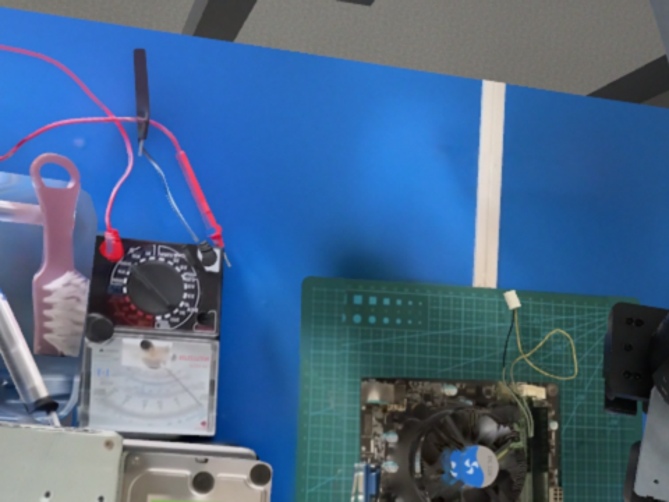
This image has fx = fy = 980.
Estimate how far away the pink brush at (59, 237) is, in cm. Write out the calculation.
Actual span ≈ 14.8 cm
Edges: (57, 154), (62, 356)
Span in pixels = sqrt((62 - 57)^2 + (356 - 154)^2) = 202 px
Depth = focal length * actual span / span in pixels = 980 * 14.8 / 202 = 71.8 cm
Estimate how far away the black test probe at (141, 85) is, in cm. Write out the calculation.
Actual span ≈ 7.3 cm
Edges: (140, 48), (144, 139)
Span in pixels = sqrt((144 - 140)^2 + (139 - 48)^2) = 91 px
Depth = focal length * actual span / span in pixels = 980 * 7.3 / 91 = 78.6 cm
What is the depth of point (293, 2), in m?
1.592
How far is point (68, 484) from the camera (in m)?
0.599
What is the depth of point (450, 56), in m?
1.635
